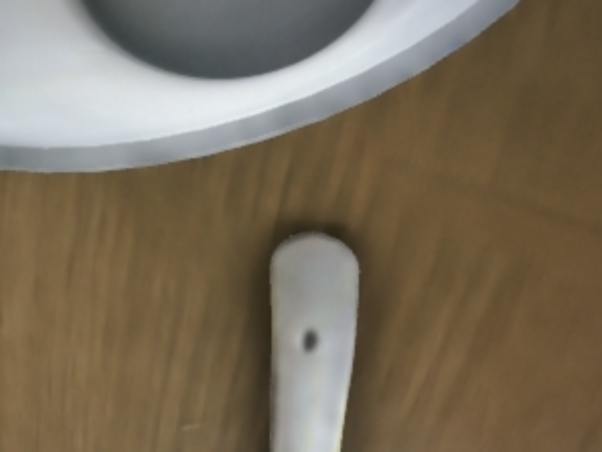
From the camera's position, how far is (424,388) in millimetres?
136

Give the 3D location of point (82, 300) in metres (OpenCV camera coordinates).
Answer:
(-0.050, 0.016, 0.128)

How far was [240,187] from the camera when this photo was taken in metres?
0.123

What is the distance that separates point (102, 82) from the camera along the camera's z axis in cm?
7.6

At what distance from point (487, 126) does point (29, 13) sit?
0.089m

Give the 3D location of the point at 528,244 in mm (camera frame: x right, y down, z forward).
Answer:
(50, 3, 127)

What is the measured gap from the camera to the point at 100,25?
0.106m

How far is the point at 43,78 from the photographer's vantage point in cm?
6.4

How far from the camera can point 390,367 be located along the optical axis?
134 mm

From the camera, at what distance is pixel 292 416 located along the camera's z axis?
0.123m

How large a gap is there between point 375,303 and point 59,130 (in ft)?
0.317

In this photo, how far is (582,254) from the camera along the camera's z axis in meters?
0.127

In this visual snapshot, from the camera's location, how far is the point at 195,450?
139 mm

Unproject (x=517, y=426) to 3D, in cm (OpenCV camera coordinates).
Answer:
(5.6, 5.0, 13.9)
